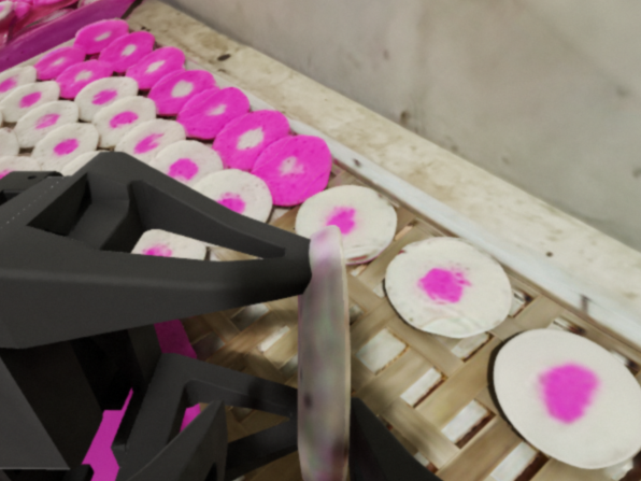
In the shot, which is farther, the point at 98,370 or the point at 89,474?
the point at 98,370

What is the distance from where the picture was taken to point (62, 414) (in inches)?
4.06

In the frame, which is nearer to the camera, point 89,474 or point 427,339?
point 89,474

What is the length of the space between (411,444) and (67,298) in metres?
0.222

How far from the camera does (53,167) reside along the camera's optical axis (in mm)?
428

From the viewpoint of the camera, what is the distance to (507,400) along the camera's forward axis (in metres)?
0.238

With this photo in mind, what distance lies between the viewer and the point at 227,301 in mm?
96

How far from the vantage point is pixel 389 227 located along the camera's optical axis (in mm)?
331

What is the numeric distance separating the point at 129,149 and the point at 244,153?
12.9 centimetres

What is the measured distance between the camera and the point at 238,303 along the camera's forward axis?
0.322 feet

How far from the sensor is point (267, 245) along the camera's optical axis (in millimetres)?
115

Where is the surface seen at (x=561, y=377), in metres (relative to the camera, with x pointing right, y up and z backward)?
(0.144, -0.083, -0.244)

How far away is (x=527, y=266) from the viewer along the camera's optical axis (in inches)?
11.57

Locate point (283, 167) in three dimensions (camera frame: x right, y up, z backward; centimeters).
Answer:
(-3.5, 6.5, -38.5)

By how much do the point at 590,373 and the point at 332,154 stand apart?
0.856 feet

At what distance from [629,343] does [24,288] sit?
12.54 inches

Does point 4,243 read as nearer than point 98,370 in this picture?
Yes

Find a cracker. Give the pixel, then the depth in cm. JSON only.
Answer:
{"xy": [172, 92], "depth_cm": 48.5}
